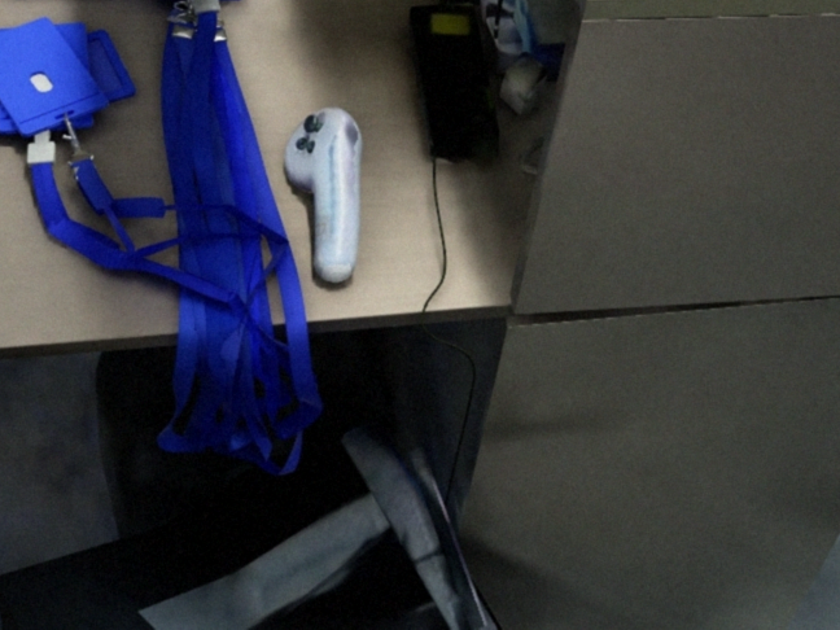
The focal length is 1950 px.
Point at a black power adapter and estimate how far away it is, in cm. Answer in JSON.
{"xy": [436, 46], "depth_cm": 147.4}
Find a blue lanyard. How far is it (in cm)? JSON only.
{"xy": [70, 233], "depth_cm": 137.5}
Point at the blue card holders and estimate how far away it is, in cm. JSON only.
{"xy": [48, 84], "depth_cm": 144.8}
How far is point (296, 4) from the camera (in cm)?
153.9
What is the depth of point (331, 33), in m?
1.522
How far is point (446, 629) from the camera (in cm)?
163.5
